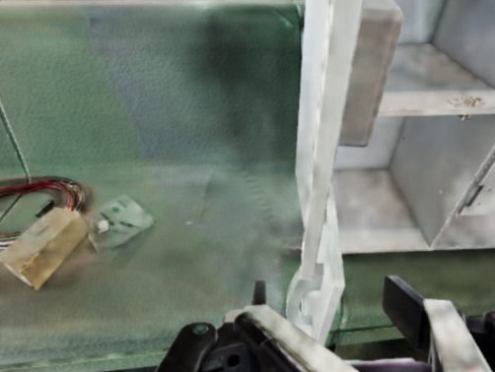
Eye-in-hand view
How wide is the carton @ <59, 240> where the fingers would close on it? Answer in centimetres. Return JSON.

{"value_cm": 9.2}

